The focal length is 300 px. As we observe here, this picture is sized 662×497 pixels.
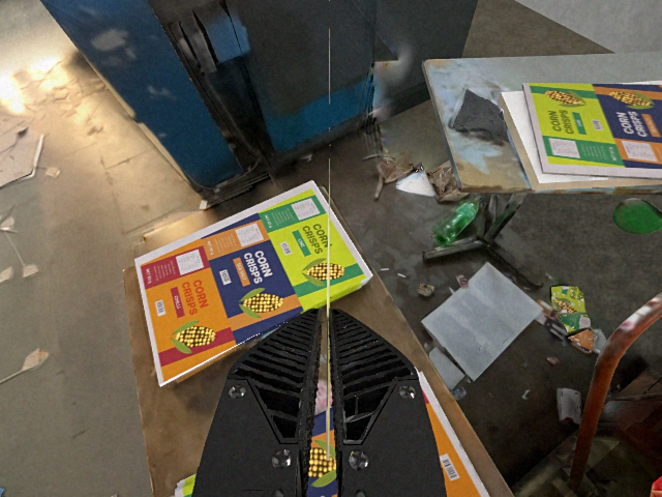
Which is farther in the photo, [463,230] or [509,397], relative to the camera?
[463,230]

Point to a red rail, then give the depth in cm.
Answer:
(605,371), 57.4 cm

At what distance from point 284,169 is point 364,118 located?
1.934 ft

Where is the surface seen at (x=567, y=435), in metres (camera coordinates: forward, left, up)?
(1.104, -0.874, -0.691)

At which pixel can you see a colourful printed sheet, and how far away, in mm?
(566, 111), 738 mm

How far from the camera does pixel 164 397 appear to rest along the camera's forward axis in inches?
24.04

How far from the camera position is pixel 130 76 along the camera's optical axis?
3.612 ft

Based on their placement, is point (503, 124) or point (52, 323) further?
point (52, 323)

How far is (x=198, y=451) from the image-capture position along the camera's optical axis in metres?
0.561

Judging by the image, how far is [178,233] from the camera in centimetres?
167.0

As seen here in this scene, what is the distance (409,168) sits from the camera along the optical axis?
1733 millimetres

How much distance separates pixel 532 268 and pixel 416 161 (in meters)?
0.842

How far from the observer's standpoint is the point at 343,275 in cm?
66.0

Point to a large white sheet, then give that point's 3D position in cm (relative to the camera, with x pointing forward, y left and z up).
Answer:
(480, 316), at (132.1, -66.2, -30.0)

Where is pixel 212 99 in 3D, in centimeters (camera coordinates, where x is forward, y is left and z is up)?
(149.0, 59.1, 74.1)

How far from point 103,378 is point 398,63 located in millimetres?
2206

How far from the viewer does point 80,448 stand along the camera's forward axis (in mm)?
1211

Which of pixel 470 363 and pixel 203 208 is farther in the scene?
pixel 203 208

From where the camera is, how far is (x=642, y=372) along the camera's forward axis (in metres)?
1.179

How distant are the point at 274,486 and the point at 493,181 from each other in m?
0.776
